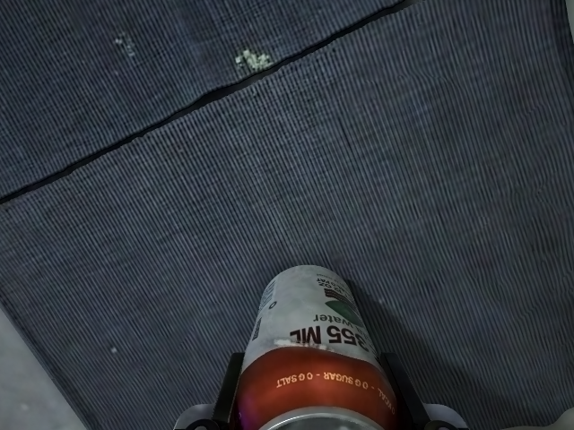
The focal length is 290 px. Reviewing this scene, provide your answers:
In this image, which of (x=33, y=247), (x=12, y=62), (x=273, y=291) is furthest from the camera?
(x=33, y=247)

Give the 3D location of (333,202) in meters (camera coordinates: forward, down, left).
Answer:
(0.207, -0.009, -0.034)

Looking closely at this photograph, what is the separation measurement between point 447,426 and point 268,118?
183 millimetres

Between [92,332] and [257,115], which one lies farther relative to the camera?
[92,332]

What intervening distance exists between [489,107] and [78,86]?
27.9 centimetres

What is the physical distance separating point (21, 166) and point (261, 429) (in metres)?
0.24

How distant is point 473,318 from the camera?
8.67 inches

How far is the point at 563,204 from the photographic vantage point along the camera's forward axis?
0.20 metres

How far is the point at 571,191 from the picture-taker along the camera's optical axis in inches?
7.90

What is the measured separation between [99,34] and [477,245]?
0.985 ft

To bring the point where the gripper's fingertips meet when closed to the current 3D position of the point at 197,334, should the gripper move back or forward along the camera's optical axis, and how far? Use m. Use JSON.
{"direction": "forward", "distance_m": 0.091}

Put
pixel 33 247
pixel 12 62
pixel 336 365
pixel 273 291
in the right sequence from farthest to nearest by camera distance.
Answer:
1. pixel 33 247
2. pixel 12 62
3. pixel 273 291
4. pixel 336 365

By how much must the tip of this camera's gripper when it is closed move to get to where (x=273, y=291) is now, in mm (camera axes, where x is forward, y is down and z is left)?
(36, -25, 21)

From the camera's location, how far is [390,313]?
222mm

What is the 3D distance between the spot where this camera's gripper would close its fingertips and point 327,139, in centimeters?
13.9

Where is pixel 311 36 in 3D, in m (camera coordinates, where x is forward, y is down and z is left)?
(0.187, -0.116, -0.016)

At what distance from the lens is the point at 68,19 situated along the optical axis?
0.627 ft

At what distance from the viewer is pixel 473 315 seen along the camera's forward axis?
220 mm

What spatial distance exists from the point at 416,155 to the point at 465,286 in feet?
0.35

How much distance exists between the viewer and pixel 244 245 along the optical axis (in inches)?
8.47

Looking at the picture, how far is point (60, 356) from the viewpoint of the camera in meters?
0.24

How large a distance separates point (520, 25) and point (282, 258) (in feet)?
0.73

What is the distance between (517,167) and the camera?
0.653 ft

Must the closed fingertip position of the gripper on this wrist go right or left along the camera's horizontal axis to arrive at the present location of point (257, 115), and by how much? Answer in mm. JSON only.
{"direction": "left", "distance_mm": 32}

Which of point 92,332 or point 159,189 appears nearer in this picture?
point 159,189

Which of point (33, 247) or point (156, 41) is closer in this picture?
point (156, 41)

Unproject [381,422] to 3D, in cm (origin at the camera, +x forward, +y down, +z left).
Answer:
(9.1, 6.6, -3.0)
